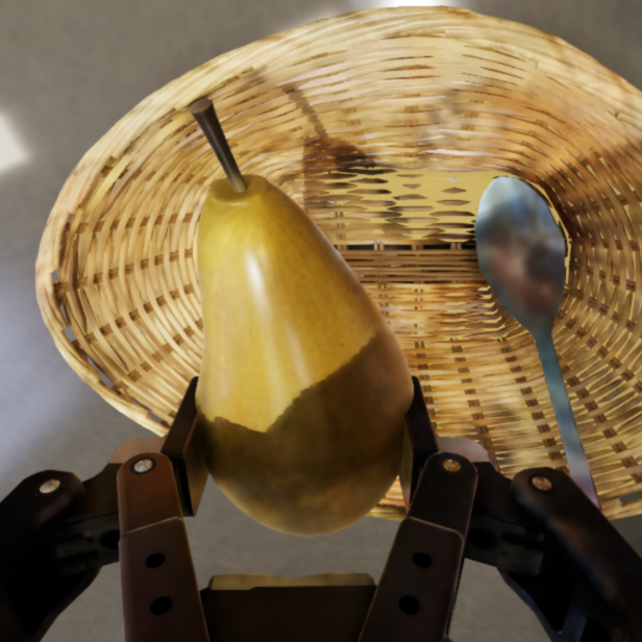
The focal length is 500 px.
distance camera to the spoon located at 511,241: 181 mm.
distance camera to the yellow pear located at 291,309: 109 mm.
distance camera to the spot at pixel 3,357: 293 mm.
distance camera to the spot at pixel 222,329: 115 mm.
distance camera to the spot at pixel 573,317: 191 mm.
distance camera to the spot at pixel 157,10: 184 mm.
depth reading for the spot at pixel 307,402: 117 mm.
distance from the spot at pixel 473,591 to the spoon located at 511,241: 230 mm.
